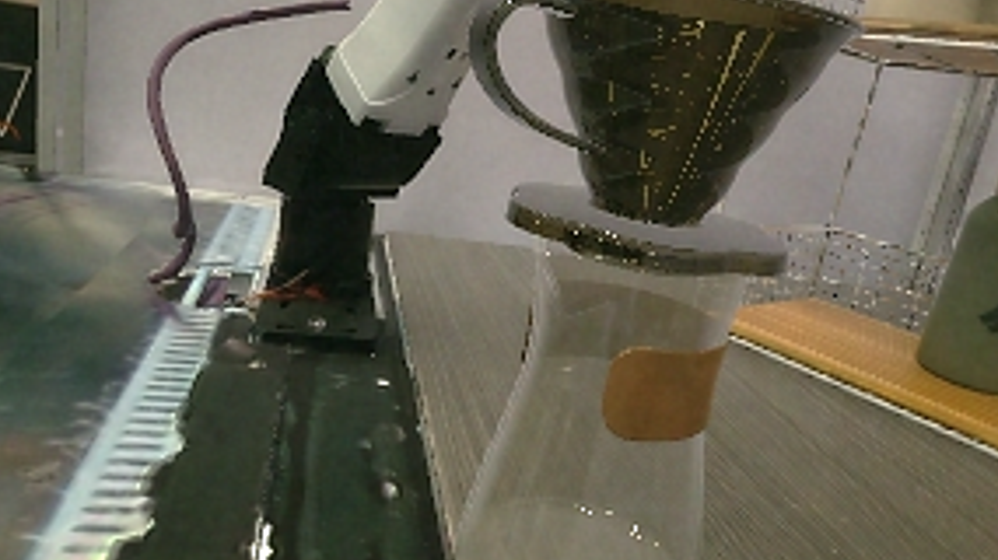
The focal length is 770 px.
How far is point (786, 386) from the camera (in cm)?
53.3
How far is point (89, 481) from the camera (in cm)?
28.7
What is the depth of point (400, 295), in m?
0.578
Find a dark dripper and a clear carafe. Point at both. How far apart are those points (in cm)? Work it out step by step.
Dark dripper: at (653, 117), depth ≈ 22.1 cm
Clear carafe: at (639, 379), depth ≈ 23.5 cm
Difference in the image plane ≈ 7.8 cm
Depth difference = 23.5 − 22.1 = 1.4 cm
Distance = √(difference in the image plane² + depth difference²) = √(7.8² + 1.4²) = 7.9 cm
